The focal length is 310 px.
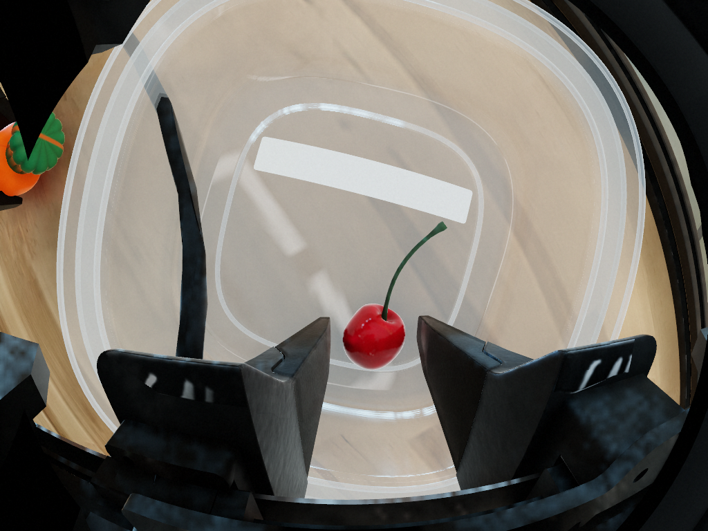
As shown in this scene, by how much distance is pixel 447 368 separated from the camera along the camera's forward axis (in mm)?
81

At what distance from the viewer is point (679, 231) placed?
102mm

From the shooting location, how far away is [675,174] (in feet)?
0.318

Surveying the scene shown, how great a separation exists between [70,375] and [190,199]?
16.1cm

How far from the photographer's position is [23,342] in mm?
32

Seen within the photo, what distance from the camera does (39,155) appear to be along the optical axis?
85mm

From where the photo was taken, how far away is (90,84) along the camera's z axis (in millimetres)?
106

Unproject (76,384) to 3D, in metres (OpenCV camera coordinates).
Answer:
(-0.168, 0.072, 0.126)

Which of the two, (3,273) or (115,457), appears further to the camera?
(3,273)

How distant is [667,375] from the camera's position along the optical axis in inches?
5.21

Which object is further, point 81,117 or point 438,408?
point 81,117

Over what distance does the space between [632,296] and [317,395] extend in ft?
0.563

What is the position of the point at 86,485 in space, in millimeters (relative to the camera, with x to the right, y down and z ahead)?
(-50, 41, 32)

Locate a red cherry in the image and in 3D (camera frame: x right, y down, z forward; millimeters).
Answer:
(376, 334), at (7, 22, 97)

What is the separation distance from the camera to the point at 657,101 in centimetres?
82.2

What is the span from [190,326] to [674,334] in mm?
265

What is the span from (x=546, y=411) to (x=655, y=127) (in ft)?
0.551

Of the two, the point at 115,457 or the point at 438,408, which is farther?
the point at 438,408
